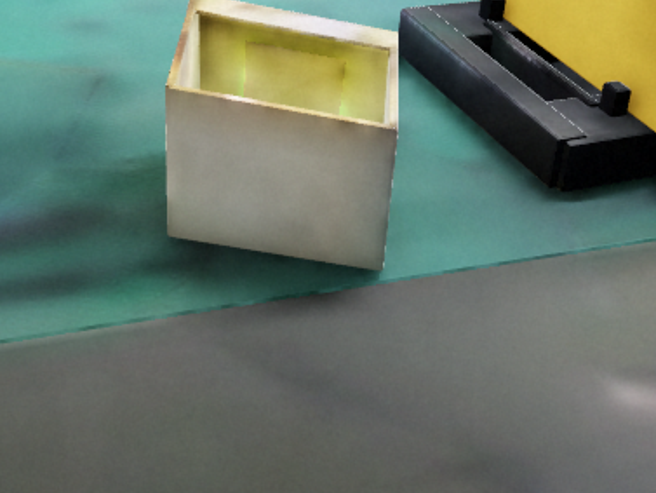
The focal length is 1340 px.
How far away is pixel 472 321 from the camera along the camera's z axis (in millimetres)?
483

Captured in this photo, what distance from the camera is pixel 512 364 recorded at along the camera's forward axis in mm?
462

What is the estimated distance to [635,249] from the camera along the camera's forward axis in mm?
534

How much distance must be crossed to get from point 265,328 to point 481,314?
3.13 inches

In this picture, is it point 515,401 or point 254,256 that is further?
point 254,256

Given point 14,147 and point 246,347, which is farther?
point 14,147

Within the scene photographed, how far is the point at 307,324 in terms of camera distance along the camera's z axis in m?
0.473

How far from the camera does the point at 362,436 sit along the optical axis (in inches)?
16.72

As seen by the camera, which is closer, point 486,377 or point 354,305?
point 486,377

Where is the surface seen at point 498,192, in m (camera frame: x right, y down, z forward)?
(0.072, -0.023, 0.563)

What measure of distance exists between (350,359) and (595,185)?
16.9 centimetres

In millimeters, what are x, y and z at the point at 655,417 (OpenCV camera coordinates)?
(109, 57, 444)

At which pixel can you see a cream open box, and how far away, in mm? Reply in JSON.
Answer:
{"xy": [260, 115], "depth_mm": 475}

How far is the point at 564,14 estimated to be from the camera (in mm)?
623

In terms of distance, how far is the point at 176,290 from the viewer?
483 millimetres

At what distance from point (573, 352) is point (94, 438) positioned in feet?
0.553

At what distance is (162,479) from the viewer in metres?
0.401

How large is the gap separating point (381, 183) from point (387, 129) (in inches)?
0.86
